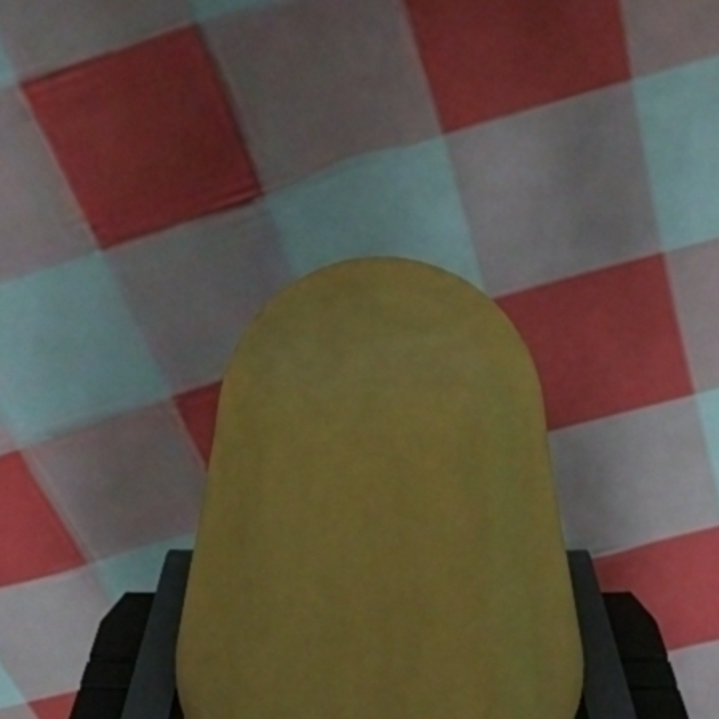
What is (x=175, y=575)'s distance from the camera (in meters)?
0.132

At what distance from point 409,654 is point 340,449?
0.067 ft

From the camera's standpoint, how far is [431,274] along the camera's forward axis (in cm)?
10.9

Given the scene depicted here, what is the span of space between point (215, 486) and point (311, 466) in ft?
0.049

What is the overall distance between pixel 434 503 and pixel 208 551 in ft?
0.085

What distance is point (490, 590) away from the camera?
0.339ft

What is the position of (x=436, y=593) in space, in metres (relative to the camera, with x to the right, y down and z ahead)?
(0.007, 0.022, 0.101)

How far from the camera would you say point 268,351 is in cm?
10.5

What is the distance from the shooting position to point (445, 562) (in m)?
0.101

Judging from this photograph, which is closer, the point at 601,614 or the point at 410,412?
the point at 410,412

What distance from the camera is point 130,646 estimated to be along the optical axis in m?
0.128

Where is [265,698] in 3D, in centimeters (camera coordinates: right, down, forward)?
(-0.9, 3.3, 10.5)

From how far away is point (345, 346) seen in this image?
0.101m

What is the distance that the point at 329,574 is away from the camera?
0.101 meters

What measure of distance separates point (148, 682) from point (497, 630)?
0.132ft

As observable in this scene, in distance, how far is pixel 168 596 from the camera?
129 millimetres

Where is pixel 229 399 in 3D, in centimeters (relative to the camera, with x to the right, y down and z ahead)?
(-1.3, 0.4, 10.9)
